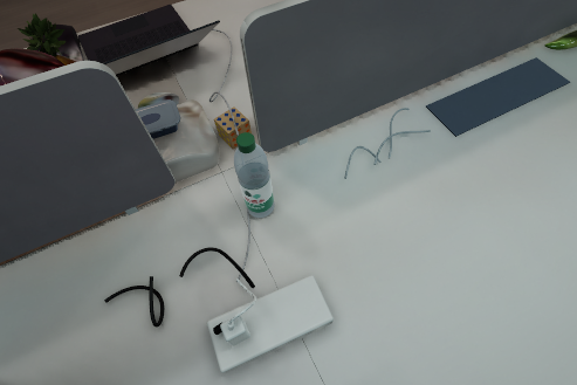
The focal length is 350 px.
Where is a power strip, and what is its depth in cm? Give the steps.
Location: (288, 310)
Edges: (210, 336), (318, 285)
Apparent span = √((318 − 210)² + (336 − 285)²) = 119 px
Real span ≈ 19.6 cm
Depth = focal length × real span / apparent span = 350 × 19.6 / 119 = 57.6 cm
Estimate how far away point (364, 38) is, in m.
0.64
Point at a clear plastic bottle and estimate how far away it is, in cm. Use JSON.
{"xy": [249, 174], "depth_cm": 57.5}
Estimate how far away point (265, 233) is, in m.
0.70
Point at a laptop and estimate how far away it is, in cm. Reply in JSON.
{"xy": [132, 36], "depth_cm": 103.5}
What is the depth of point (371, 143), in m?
0.81
